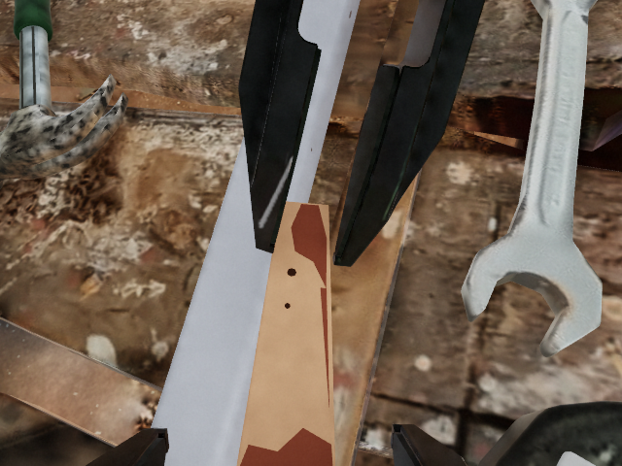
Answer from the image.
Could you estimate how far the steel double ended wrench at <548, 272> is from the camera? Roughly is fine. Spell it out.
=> eight inches
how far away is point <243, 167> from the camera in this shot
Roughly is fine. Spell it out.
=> ten inches
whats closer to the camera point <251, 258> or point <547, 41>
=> point <251, 258>
